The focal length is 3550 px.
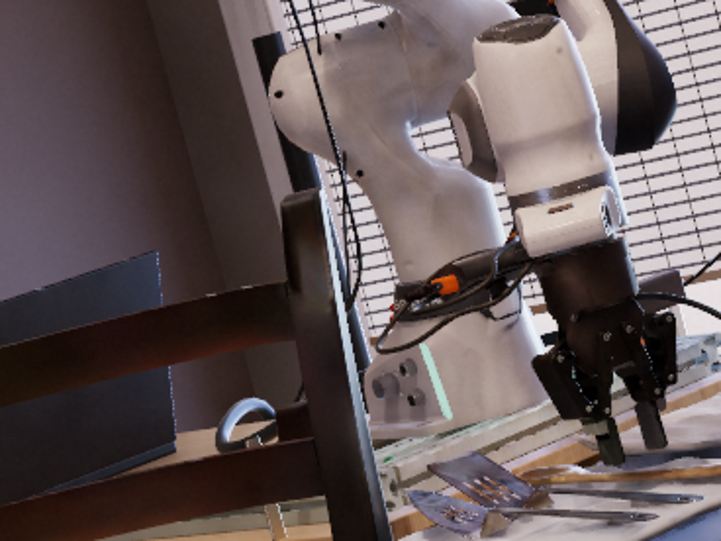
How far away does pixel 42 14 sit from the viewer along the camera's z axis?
4.48 metres

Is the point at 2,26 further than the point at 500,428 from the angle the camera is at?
Yes

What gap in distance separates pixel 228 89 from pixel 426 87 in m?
1.31

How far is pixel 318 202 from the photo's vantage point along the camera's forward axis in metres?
2.96

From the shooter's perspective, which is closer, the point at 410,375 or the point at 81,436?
the point at 410,375

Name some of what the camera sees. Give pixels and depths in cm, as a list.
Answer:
- slotted spatula (463, 473): 288.0 cm
- wooden spoon (565, 475): 289.5 cm

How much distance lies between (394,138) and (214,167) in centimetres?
134.4

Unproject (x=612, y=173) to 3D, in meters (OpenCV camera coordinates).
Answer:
(0.198, -0.076, 2.792)

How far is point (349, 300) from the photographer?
3271mm

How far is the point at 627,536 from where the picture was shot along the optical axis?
2.64m

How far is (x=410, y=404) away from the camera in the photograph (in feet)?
11.08

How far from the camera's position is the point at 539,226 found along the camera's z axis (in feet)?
8.97

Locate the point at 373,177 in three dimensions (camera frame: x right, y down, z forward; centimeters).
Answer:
(1.2, -8.8, 334.4)

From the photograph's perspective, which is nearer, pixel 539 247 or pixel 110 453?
pixel 539 247

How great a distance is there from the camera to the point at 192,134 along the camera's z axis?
466.2 cm

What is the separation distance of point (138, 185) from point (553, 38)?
1858 mm

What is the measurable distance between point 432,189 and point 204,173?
4.461ft

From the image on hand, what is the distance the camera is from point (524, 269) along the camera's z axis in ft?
8.98
